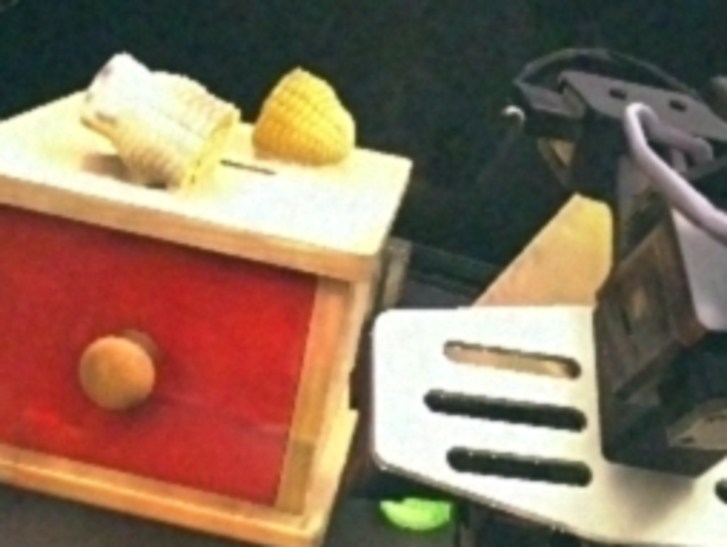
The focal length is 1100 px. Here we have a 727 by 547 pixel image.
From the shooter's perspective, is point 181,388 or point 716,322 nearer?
point 716,322

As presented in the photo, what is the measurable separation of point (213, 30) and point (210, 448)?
396mm

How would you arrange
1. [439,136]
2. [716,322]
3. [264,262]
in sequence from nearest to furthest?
[716,322]
[264,262]
[439,136]

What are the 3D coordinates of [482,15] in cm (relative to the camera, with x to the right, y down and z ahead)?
(7.0, -15.3, 65.1)

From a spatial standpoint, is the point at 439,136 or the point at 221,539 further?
the point at 439,136

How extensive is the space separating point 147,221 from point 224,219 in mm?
24

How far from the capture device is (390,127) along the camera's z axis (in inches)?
27.01

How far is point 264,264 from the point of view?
35.7 cm

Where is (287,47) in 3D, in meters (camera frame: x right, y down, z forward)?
(-0.048, -0.143, 0.695)

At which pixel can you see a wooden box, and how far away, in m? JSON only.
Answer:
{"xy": [233, 353], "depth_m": 0.368}

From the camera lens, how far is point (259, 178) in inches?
15.87

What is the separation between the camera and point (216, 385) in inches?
14.66

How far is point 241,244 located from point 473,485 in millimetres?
118

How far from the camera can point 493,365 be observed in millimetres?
495

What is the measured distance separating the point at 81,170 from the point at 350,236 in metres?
0.094

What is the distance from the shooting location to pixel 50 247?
14.35 inches

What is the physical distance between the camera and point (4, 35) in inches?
29.91

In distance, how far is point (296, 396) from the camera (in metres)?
0.370
